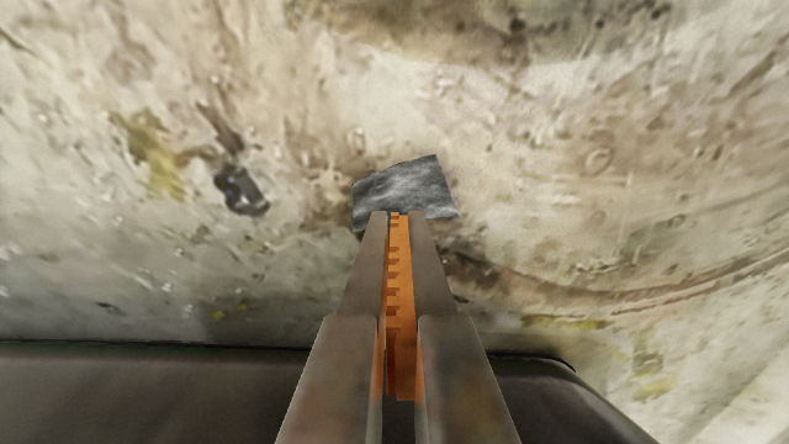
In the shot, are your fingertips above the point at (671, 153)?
No.

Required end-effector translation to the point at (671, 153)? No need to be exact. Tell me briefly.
Should be 11cm to the right, 1cm up and 4cm forward.

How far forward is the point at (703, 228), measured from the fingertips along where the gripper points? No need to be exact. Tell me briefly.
4cm in the pointing direction.

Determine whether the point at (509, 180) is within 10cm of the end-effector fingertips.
yes

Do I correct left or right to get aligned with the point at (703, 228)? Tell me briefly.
My answer: right.

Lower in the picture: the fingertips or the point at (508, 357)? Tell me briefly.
In the picture, the point at (508, 357) appears lower than the fingertips.

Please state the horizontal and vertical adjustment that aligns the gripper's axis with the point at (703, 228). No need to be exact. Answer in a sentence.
In the tool frame, pointing the fingers straight at the point at (703, 228) calls for a shift of 13cm to the right and 2cm down.

